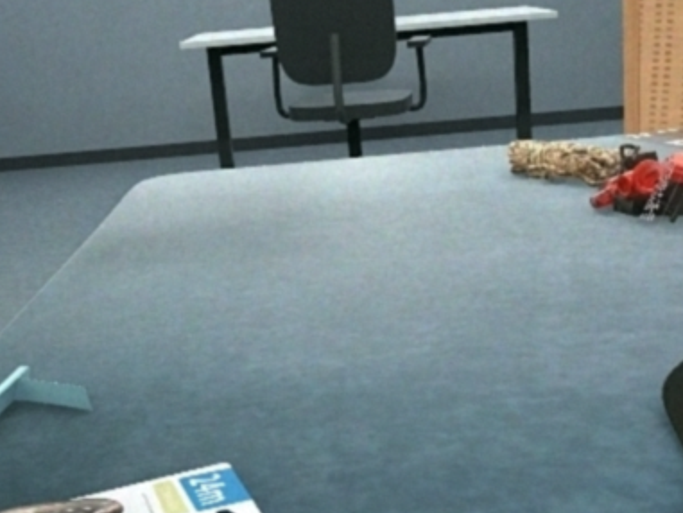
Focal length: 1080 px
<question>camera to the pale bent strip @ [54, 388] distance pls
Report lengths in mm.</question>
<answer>The range from the camera to the pale bent strip @ [54, 388] is 657 mm.</answer>
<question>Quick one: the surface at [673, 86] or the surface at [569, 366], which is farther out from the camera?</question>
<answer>Comparing the surface at [569, 366] with the surface at [673, 86], the object at greater depth is the surface at [673, 86].</answer>
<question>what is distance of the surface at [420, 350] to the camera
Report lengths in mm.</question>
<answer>The surface at [420, 350] sits 698 mm from the camera.</answer>
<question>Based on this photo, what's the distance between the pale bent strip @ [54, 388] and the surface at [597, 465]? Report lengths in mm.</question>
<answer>In the real scene, the pale bent strip @ [54, 388] and the surface at [597, 465] are separated by 329 mm, point to point.</answer>
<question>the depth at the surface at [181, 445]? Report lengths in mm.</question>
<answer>The image puts the surface at [181, 445] at a depth of 585 mm.</answer>
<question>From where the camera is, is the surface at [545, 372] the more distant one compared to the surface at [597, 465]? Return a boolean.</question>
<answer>True</answer>
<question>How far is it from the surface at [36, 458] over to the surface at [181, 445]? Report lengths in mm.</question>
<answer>Straight-line distance, the surface at [36, 458] to the surface at [181, 445]: 79 mm.</answer>
